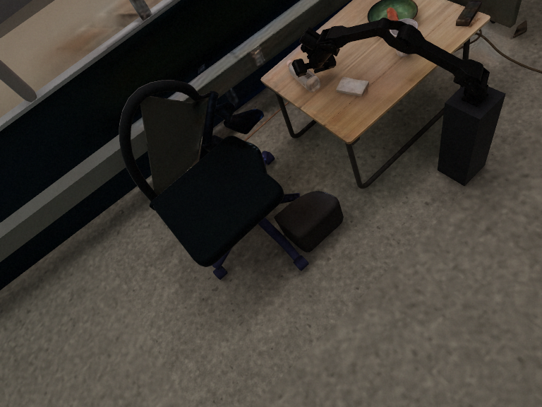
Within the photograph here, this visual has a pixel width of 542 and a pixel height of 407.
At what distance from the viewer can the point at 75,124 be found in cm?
187.4

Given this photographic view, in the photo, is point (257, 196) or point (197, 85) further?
point (197, 85)

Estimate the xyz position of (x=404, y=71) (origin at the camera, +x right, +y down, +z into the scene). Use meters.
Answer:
(0.535, -0.526, 1.539)

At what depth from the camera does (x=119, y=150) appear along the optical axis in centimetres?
187.5

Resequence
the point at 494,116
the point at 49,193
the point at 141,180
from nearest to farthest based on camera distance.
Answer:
the point at 494,116 → the point at 141,180 → the point at 49,193

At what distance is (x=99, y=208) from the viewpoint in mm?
2276

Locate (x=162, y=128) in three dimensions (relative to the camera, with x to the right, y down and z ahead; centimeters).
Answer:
(-45.0, -30.9, 159.9)

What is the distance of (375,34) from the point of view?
4.253 feet

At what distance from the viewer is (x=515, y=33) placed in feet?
6.58

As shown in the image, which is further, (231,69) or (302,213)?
(231,69)

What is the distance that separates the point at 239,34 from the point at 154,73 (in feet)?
1.66

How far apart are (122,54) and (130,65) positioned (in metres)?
0.07

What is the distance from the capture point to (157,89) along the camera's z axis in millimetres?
1447

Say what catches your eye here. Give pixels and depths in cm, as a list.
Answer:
- office chair [229,168]: 159.6 cm
- dark oblong block [468,8]: 156.4 cm
- dark brown rounded block [301,220]: 164.6 cm
- rectangular block [358,90]: 154.1 cm

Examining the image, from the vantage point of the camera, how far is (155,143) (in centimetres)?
161.8

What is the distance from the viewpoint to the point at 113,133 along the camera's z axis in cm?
202.1

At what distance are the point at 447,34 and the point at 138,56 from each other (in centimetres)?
137.5

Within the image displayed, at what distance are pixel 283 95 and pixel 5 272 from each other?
1859mm
